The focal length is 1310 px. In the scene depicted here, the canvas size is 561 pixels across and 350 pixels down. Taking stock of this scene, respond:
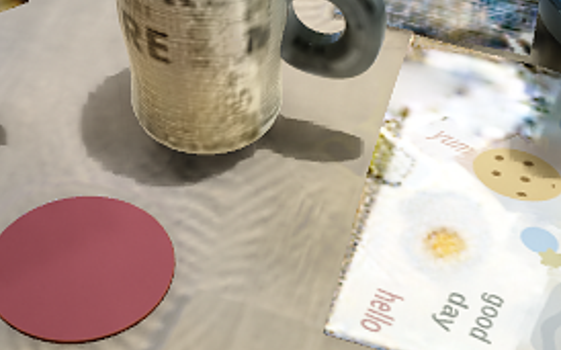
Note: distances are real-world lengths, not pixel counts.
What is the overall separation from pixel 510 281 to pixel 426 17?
189 mm

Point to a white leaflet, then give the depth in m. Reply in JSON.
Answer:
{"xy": [484, 199], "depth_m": 0.673}

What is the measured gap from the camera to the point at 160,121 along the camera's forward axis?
26.82 inches

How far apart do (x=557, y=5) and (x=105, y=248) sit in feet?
1.042

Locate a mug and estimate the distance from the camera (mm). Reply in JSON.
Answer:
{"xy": [195, 80], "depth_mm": 648}

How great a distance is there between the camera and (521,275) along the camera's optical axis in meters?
0.637

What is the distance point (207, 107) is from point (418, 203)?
0.118m

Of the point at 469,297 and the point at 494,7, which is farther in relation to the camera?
the point at 494,7

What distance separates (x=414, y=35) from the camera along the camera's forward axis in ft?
2.494

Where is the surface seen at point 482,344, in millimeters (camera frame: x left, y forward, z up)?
(-93, 609, -79)

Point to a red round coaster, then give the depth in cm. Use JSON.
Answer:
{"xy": [41, 281], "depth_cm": 63.0}

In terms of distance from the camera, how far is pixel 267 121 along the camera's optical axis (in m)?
0.694

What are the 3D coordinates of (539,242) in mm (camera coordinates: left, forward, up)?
(-129, 652, -34)

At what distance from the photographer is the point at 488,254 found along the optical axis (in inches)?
25.47

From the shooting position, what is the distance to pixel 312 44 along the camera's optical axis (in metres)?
0.660

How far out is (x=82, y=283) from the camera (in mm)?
630

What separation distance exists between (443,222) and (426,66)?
0.117m

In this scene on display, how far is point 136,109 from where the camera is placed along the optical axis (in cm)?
69.8
